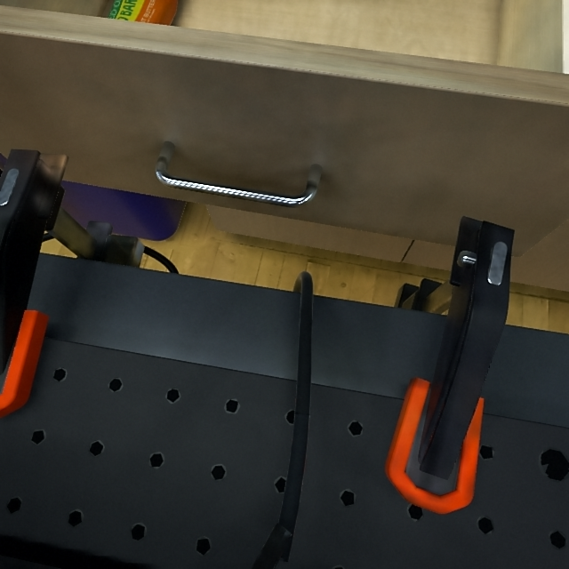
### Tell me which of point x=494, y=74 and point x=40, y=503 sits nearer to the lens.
point x=40, y=503

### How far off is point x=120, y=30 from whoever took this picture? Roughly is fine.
about 0.21 meters

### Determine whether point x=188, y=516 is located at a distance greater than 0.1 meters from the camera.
yes

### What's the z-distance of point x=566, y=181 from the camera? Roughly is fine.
about 0.23 meters

